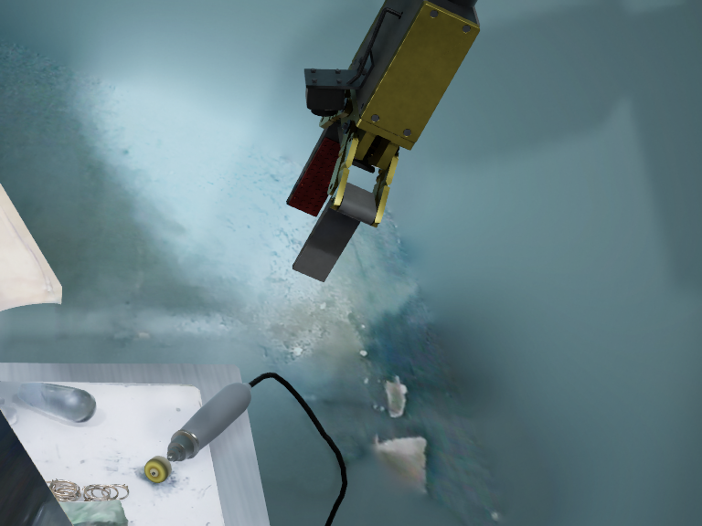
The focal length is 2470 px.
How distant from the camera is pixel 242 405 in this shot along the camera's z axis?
1.838m

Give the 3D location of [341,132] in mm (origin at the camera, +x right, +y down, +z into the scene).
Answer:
(-6, -86, 1626)

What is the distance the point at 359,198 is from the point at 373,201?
0.037 feet

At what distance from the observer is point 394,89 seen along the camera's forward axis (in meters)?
1.551

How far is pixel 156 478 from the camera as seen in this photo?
175.1 centimetres

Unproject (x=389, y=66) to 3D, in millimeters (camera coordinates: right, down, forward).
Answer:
(24, -123, 1543)

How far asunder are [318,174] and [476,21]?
0.187 m

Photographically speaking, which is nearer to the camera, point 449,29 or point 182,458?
point 449,29

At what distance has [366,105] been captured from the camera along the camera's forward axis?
5.104 feet

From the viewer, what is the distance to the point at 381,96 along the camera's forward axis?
1552 millimetres

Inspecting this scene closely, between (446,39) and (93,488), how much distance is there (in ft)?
1.405

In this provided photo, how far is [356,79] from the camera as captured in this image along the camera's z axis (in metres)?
1.593

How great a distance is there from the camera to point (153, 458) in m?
1.750

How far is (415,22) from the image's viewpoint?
153.0 centimetres

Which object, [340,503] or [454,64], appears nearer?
[454,64]

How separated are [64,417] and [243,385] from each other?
137 mm

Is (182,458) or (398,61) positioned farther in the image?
(182,458)
